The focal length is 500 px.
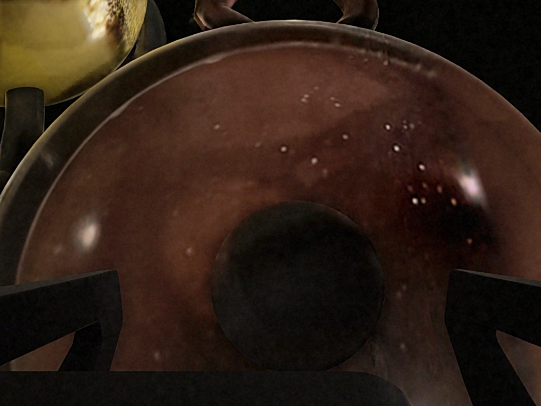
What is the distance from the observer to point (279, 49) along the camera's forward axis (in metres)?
0.20

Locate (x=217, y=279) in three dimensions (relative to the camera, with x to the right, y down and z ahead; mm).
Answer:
(-14, 20, 130)

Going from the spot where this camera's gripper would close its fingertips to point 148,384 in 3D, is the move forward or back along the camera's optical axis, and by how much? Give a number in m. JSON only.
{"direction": "back", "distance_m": 0.082}

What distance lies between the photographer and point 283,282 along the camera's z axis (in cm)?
12.7

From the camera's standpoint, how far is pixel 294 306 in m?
0.12

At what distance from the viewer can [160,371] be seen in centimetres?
4.0

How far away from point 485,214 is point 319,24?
100 mm

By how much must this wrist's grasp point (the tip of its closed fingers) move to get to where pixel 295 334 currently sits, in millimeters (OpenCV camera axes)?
(3, 10, 1)

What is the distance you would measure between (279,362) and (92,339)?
4.5cm

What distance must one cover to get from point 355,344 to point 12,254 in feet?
0.42

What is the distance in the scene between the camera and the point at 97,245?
0.553 ft

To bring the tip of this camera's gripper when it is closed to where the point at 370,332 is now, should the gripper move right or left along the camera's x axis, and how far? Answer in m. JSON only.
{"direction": "right", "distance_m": 0.022}

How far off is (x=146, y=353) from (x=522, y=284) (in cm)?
11.0

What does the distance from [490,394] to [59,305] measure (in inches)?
3.28

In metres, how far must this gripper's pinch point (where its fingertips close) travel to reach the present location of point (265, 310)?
0.007

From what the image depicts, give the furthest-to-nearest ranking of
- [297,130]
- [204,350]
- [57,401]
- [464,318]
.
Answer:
[297,130]
[204,350]
[464,318]
[57,401]

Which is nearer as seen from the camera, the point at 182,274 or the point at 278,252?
the point at 278,252

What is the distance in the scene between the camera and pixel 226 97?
0.19 m

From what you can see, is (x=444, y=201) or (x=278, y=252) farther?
(x=444, y=201)

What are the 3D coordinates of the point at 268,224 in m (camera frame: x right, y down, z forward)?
(0.000, 0.006, 0.131)

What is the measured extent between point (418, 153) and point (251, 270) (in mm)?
83

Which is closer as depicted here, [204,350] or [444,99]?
[204,350]

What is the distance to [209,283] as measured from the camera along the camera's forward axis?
15.6cm

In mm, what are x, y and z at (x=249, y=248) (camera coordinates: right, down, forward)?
(-5, 12, 129)

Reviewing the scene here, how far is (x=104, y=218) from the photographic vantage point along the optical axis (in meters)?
0.17

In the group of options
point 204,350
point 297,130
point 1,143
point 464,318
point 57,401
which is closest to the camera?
point 57,401

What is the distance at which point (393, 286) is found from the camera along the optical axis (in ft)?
0.51
